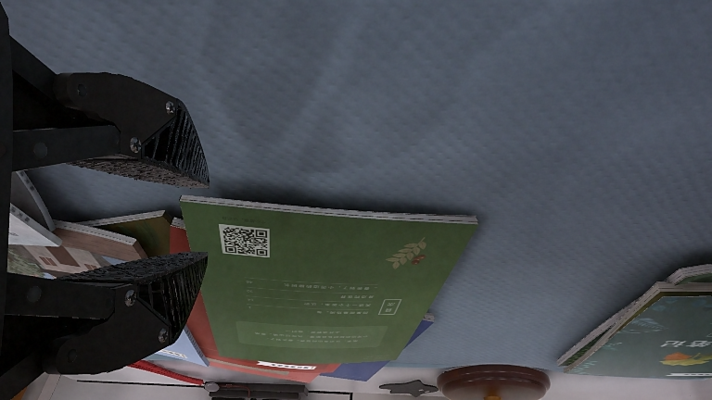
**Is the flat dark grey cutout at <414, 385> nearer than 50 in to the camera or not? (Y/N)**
Y

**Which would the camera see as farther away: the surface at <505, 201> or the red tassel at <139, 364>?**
The red tassel at <139, 364>, by depth.

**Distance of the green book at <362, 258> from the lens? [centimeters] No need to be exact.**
About 26 cm from the camera.

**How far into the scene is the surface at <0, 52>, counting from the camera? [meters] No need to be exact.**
0.07 m.

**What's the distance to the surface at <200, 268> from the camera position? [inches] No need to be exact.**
The depth is 7 in.

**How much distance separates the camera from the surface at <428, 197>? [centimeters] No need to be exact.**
I'd say 24 cm.

